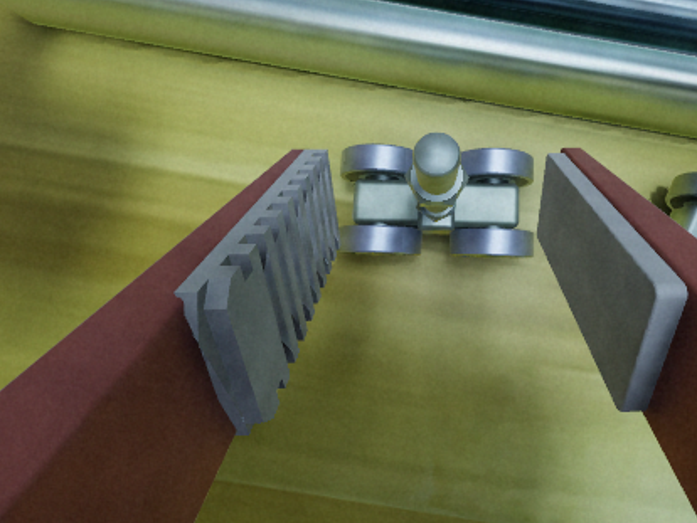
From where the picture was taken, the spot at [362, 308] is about 0.182 meters away.
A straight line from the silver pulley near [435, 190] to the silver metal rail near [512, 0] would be 0.135 meters long.
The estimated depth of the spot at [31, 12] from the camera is 0.207 meters.
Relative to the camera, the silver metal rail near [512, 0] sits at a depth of 0.158 meters.
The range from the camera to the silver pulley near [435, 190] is 0.098 meters.
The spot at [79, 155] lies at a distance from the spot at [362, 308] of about 0.147 meters.
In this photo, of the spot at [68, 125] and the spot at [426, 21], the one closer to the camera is the spot at [426, 21].
